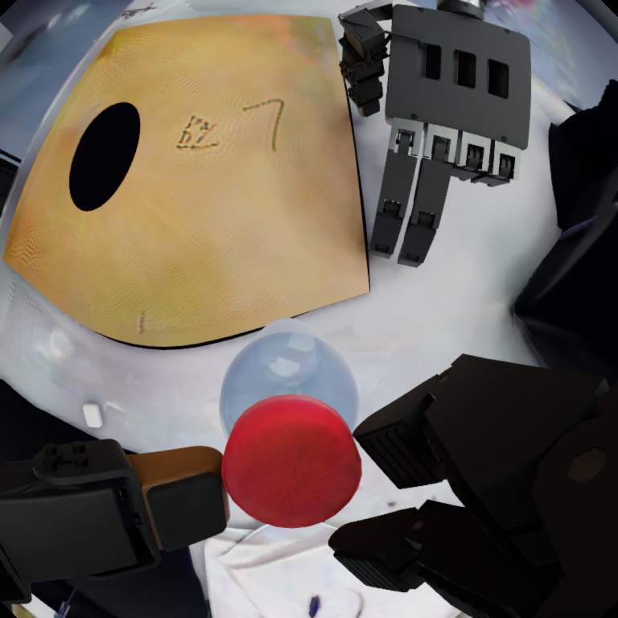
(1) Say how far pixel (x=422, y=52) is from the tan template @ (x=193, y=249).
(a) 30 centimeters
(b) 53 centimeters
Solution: (a)
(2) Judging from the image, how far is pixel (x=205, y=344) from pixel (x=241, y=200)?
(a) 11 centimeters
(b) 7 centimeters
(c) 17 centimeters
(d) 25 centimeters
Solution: (c)
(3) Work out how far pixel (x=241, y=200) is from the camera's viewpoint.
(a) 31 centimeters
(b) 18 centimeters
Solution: (a)
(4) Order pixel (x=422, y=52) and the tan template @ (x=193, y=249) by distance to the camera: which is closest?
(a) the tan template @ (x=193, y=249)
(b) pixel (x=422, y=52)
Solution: (b)
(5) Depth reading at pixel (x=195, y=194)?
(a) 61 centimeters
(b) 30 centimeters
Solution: (b)
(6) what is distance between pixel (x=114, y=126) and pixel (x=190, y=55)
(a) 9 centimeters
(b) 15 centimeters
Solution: (b)
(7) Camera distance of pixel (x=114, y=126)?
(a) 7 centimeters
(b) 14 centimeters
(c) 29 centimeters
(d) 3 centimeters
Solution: (c)
